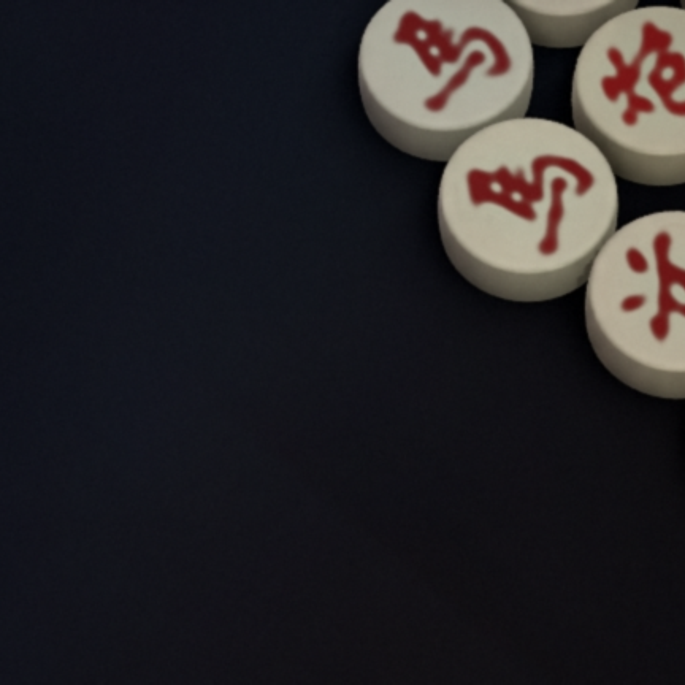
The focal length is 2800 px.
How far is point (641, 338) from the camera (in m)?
0.403
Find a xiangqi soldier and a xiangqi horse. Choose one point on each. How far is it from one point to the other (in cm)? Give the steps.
Xiangqi soldier: at (658, 271), depth ~ 40.8 cm
Xiangqi horse: at (511, 224), depth ~ 41.1 cm
Difference in the image plane ~ 2.3 cm
Depth difference = 41.1 - 40.8 = 0.3 cm
Straight-line distance = sqrt(difference in the image plane**2 + depth difference**2) = sqrt(2.3**2 + 0.3**2) = 2.3 cm
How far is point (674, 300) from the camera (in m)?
0.406
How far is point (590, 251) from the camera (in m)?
0.410
